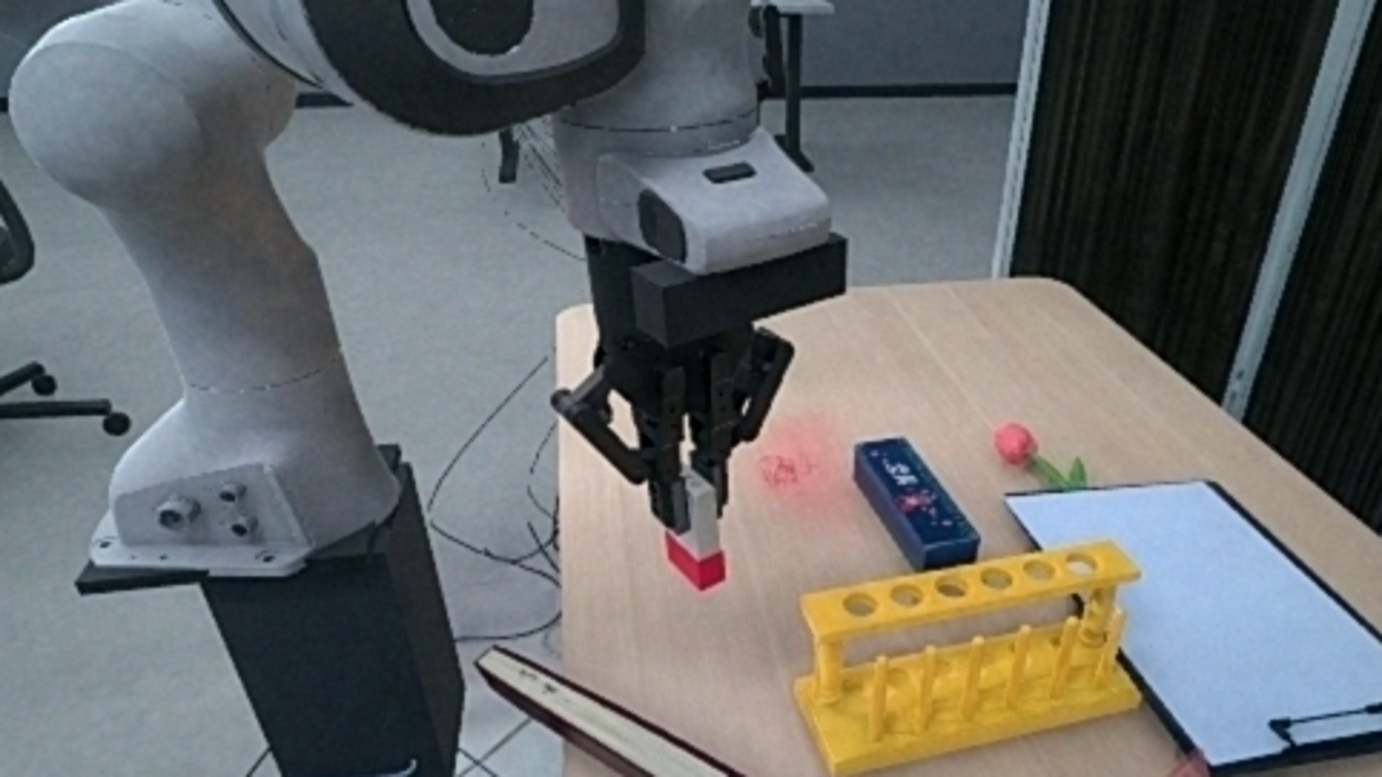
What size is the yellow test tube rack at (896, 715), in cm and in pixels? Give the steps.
Physical size ≈ 21.6 cm
Opposite edges: (794, 690), (1123, 630)
Size in pixels = √((1123 − 794)² + (690 − 630)²) = 334 px
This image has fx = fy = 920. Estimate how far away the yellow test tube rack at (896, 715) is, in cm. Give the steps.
Depth = focal length × physical size / size in pixels = 920 × 21.6 / 334 = 59.5 cm
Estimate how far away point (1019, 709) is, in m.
0.603
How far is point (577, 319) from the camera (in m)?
1.140
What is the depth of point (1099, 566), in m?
0.614
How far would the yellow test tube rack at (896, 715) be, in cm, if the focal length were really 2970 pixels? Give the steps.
Depth = focal length × physical size / size in pixels = 2970 × 21.6 / 334 = 192.1 cm
